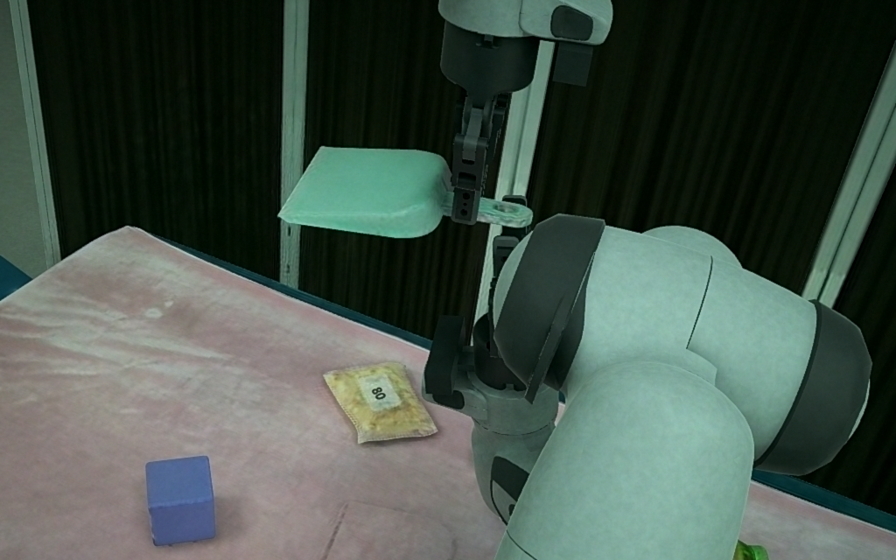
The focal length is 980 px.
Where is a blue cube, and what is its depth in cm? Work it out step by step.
Location: (192, 499)
Edge pixels: (175, 458), (185, 542)
Size in pixels = √((185 − 175)² + (542 − 458)²) = 85 px
Actual size ≈ 9.4 cm
Distance from the camera = focal length × actual size / size in pixels = 980 × 9.4 / 85 = 108.4 cm
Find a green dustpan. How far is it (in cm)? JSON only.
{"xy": [383, 185], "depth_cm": 83.5}
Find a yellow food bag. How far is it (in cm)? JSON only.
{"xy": [374, 401], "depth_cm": 130.1}
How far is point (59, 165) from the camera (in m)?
1.674
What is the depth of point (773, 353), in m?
0.521
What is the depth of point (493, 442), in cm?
94.5
